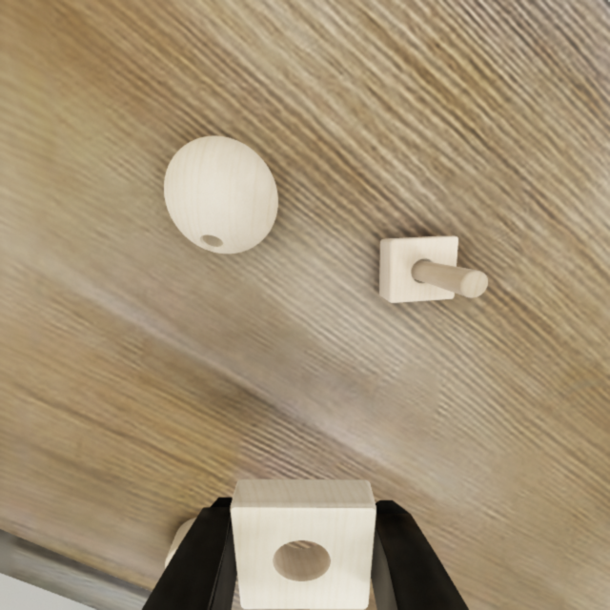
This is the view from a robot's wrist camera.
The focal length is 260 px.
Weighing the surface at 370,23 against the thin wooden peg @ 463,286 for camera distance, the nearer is the thin wooden peg @ 463,286.
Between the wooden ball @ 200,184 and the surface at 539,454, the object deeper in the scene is the surface at 539,454.
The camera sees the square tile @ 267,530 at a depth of 7.6 cm.
